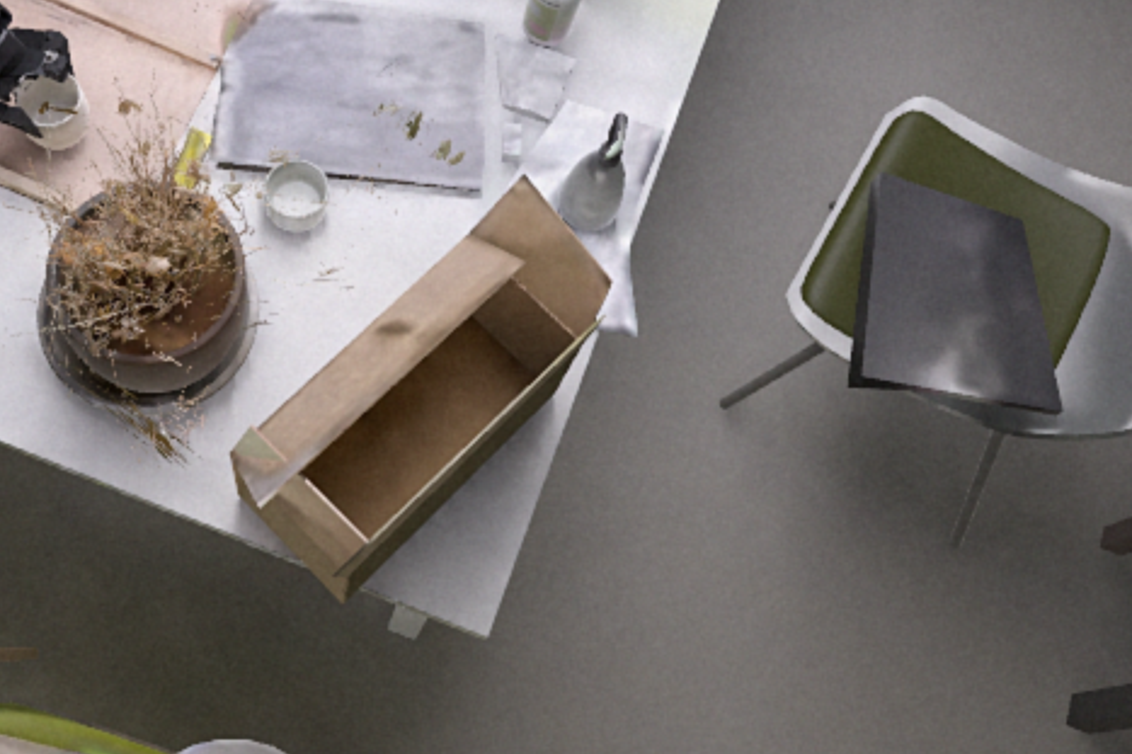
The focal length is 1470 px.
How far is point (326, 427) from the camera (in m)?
1.560
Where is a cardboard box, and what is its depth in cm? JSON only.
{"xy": [478, 330], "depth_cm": 189.3}
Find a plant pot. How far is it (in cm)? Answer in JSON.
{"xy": [149, 318], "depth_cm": 162.8}
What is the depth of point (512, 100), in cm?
201.4
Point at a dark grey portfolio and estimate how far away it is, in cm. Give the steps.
Location: (917, 267)
Edge pixels: (860, 279), (1039, 304)
Apparent size = sqrt((1039 - 860)^2 + (304 - 279)^2) = 181 px
True size ≈ 25.5 cm
Distance from the camera = focal length * true size / apparent size = 1470 * 25.5 / 181 = 207.1 cm
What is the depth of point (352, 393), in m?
1.587
